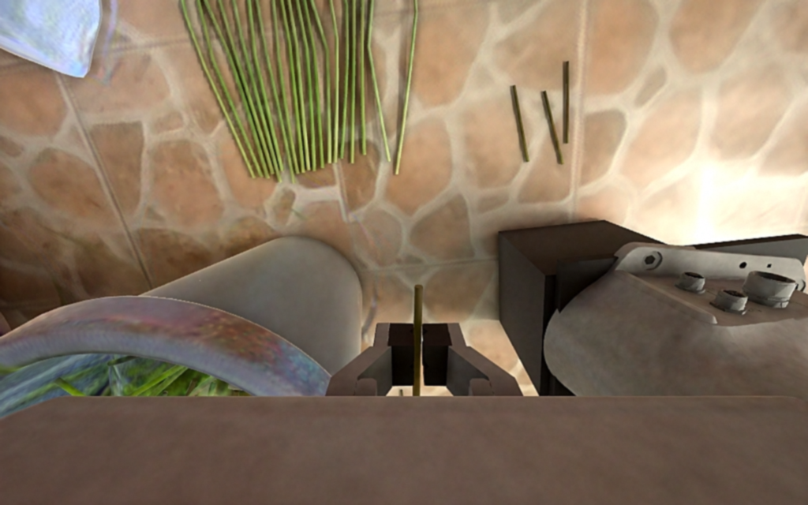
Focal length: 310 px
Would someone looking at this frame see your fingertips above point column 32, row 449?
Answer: Yes.
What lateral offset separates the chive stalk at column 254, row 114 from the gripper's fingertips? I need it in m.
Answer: 0.182 meters left, roughly.
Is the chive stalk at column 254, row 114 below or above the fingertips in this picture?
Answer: In the picture, the chive stalk at column 254, row 114 is above the fingertips.
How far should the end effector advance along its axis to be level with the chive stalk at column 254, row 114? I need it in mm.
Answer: 287 millimeters.
